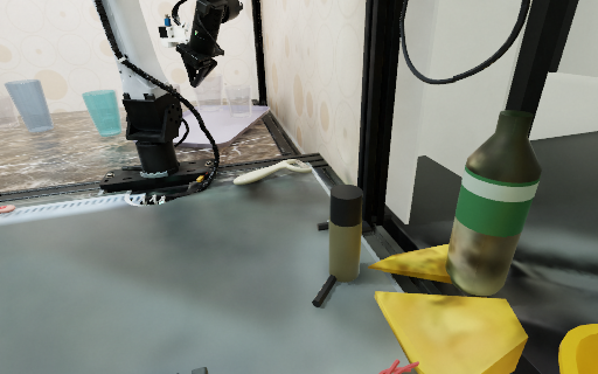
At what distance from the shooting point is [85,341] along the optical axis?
11.64 inches

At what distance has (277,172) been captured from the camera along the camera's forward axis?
618 mm

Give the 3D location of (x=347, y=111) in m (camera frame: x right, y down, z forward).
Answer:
(0.078, -0.121, 0.521)

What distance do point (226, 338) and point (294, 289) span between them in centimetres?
8.5

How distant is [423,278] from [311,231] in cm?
15.1

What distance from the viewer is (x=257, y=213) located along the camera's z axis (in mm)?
486

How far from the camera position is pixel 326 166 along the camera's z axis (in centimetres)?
64.6

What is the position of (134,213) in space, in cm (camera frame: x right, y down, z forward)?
(-25.4, 4.1, 50.0)

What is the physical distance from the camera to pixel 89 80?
3.948ft

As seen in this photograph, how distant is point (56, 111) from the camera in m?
1.218

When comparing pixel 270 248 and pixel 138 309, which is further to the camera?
pixel 270 248

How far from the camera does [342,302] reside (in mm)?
326

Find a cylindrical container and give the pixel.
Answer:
(347, 226)

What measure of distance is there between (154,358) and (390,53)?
14.78 inches

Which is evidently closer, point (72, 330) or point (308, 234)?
point (72, 330)

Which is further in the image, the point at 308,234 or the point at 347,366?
the point at 308,234

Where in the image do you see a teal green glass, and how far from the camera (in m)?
(104, 124), 0.867 m

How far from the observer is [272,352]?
0.915 ft

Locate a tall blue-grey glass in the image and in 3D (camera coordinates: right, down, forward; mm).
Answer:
(28, 99), at (-761, -245, 909)

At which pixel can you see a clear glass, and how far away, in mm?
(243,105), 971 mm

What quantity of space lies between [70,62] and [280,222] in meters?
1.178
